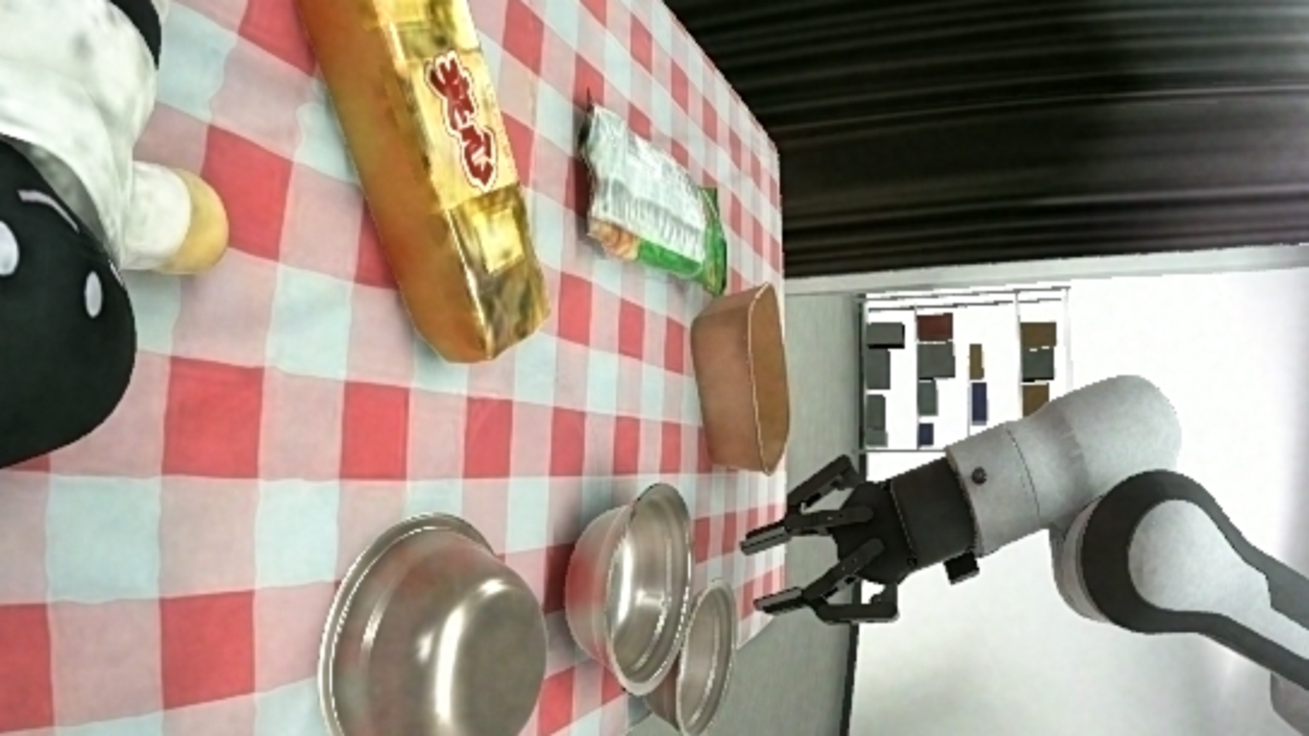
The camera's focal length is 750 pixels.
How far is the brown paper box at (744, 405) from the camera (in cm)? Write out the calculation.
Physical size ≈ 15.6 cm
Edges: (730, 293), (753, 470)
Apparent size = √((753 - 730)² + (470 - 293)²) = 178 px
Distance from the camera = focal length · physical size / apparent size = 750 · 15.6 / 178 = 65.7 cm
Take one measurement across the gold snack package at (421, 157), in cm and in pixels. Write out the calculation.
Physical size ≈ 6.6 cm
Edges: (358, 179), (505, 130)
Apparent size = √((505 - 358)² + (179 - 130)²) = 155 px
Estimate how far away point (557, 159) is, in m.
0.444
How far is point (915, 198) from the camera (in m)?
0.884
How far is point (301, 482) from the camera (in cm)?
26.3
